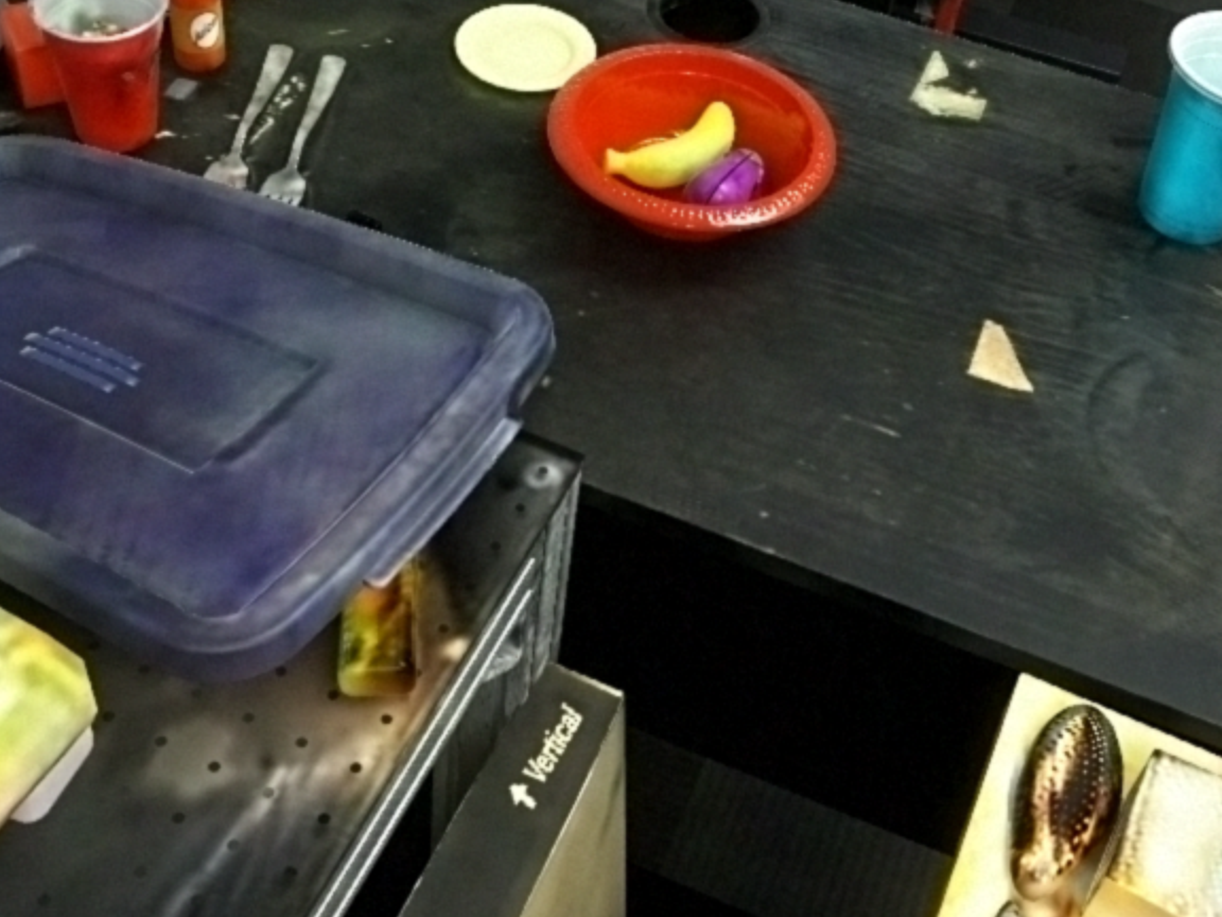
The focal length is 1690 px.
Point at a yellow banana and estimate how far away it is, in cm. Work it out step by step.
Position in the image: (650, 166)
Edge pixels: (624, 176), (733, 128)
Apparent size = sqrt((733 - 624)^2 + (176 - 128)^2) = 119 px
Real size: about 7.8 cm
Depth = focal length * real size / apparent size = 1690 * 7.8 / 119 = 110.8 cm
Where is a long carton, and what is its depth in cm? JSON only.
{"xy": [499, 850], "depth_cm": 83.1}
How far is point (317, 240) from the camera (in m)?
0.83
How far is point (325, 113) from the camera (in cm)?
109.2
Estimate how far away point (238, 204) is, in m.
0.85
